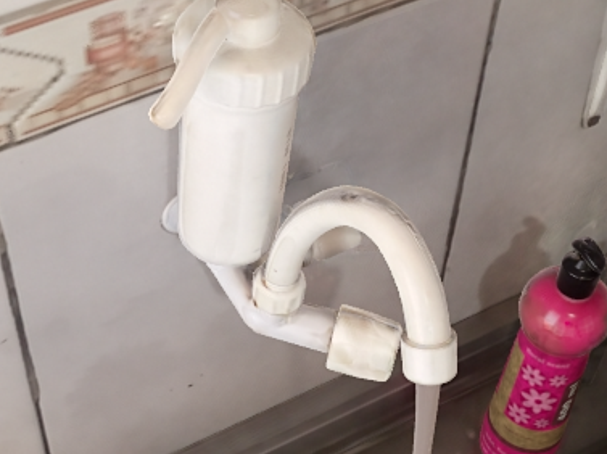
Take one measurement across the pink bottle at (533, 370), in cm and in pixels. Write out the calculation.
Physical size ~ 5.7 cm
Edges: (506, 362), (579, 385)
Apparent size = sqrt((579 - 506)**2 + (385 - 362)**2) = 77 px
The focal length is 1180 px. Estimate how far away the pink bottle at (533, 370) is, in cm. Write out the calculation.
Depth = focal length * physical size / apparent size = 1180 * 5.7 / 77 = 87.4 cm
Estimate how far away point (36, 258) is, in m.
0.718
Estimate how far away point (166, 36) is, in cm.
65.0
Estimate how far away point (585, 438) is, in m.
1.024
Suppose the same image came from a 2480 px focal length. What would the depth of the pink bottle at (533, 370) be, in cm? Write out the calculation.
Depth = focal length * physical size / apparent size = 2480 * 5.7 / 77 = 183.6 cm
